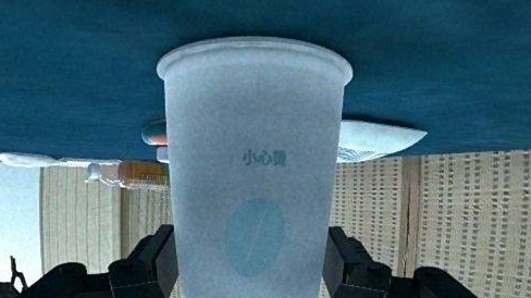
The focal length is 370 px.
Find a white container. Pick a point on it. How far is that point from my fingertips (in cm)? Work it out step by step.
Where the fingertips would meet: at (250, 248), depth ≈ 15.2 cm
White container: at (225, 165), depth ≈ 11.0 cm
Forward = object depth - fingertip depth = 11.0 - 15.2 = -4.2 cm
Right of the fingertips ≈ -0.6 cm
Down from the fingertips ≈ -3.5 cm
Total distance = √(forward² + right² + down²) = √((-4.2)² + (-0.6)² + (-3.5)²) = 5.5 cm
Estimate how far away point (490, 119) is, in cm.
21.2
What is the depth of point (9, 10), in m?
0.078
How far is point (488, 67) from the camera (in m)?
0.119
